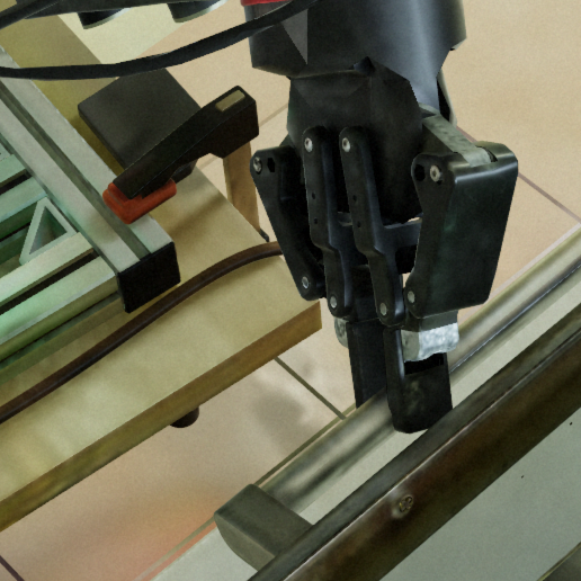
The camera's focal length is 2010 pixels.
point (416, 314) z-depth = 66.2 cm
closer: point (63, 197) or point (220, 15) = point (63, 197)
point (432, 74)-to-point (162, 377) depth gap = 51.1 cm
depth reading for point (276, 311) = 119.1 cm
point (18, 50) distance to camera = 132.4 cm
range point (276, 311) to point (18, 50) = 27.4 cm
distance from point (416, 314) to point (63, 197) = 56.7 cm
